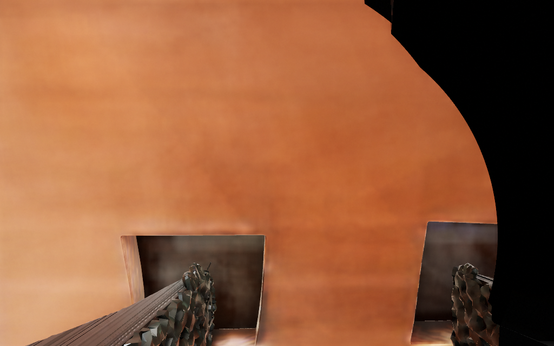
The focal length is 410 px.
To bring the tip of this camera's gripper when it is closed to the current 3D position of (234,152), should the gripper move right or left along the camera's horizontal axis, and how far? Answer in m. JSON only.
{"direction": "left", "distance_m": 0.023}

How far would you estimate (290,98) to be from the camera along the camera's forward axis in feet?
0.283

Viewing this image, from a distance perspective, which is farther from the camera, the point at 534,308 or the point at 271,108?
the point at 271,108

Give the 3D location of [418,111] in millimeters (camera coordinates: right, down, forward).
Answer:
(30, -13, 88)

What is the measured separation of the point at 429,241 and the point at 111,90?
9.9 cm

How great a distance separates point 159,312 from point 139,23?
0.055 meters

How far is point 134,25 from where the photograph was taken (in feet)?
0.265

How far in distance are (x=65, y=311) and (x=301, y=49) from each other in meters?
0.086

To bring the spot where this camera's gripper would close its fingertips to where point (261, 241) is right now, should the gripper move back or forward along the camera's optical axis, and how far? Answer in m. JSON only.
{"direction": "forward", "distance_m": 0.019}

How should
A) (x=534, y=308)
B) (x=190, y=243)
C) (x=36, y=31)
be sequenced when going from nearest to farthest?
(x=534, y=308) → (x=36, y=31) → (x=190, y=243)

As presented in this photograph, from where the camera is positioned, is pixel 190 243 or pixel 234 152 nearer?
pixel 234 152

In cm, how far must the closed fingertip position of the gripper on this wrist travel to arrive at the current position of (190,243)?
4.5

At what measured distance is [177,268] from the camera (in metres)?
0.127

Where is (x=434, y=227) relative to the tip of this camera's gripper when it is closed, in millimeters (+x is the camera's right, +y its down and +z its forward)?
(34, -14, 19)

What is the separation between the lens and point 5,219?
9.4 centimetres

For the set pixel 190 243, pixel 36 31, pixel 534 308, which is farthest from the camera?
pixel 190 243

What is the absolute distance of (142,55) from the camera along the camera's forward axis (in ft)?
0.272

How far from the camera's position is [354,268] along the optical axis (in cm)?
10.0

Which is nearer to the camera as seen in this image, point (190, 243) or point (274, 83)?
point (274, 83)

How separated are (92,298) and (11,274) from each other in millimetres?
20

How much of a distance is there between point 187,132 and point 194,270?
3.1 cm

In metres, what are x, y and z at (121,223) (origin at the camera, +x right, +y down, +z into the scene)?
(-0.036, 0.012, 0.095)

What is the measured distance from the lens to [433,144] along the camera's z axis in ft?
0.295

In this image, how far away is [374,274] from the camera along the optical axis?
3.97 inches

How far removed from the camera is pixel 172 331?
0.068 metres

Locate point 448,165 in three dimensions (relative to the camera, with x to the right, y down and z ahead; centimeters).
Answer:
(3.8, -0.2, 9.2)

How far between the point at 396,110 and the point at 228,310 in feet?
0.278
